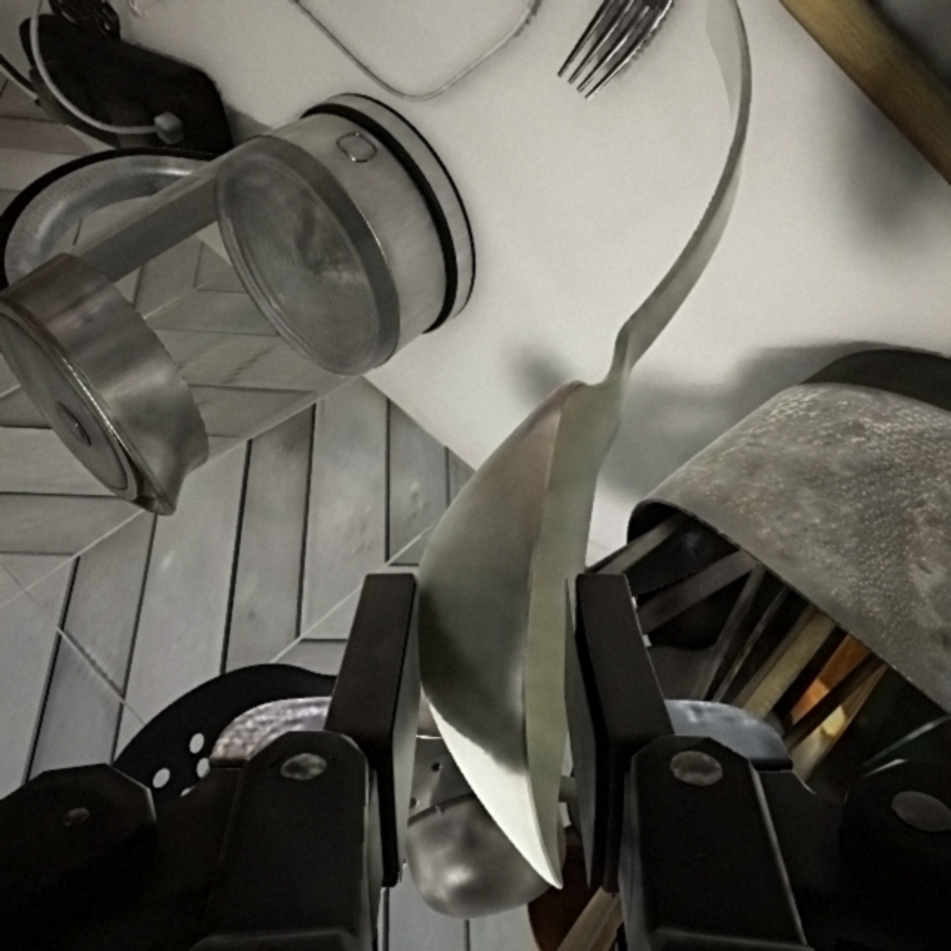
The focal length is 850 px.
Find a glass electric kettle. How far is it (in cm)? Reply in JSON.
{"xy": [138, 381], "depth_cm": 40.1}
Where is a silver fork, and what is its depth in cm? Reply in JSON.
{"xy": [644, 5], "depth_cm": 34.5}
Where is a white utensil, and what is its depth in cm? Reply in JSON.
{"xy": [491, 663], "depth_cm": 10.2}
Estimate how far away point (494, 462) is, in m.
0.12
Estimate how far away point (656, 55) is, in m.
0.36
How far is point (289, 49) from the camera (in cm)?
52.3
